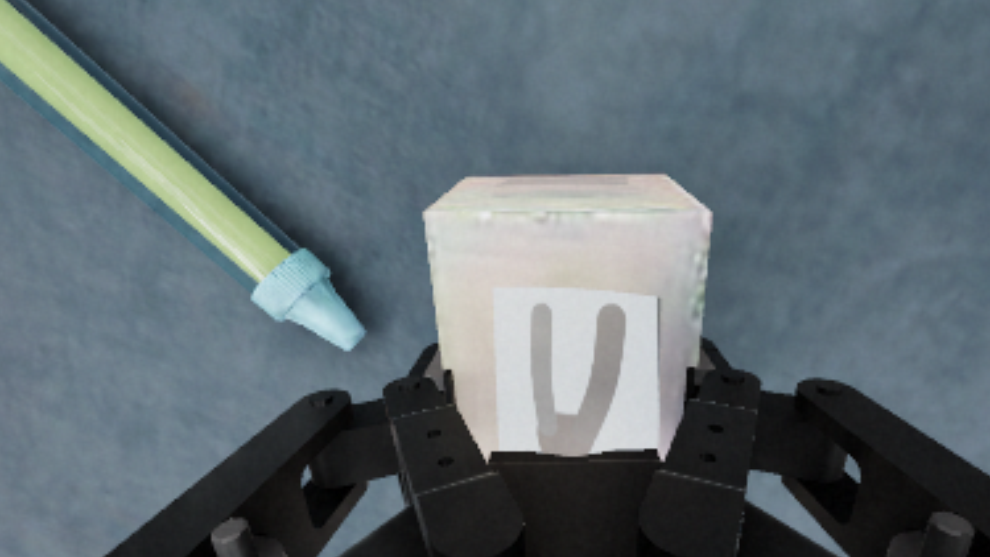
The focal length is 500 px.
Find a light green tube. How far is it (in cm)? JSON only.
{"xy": [43, 64], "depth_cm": 17.8}
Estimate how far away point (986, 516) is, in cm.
7.1
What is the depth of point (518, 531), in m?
0.062
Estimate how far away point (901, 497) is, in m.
0.081
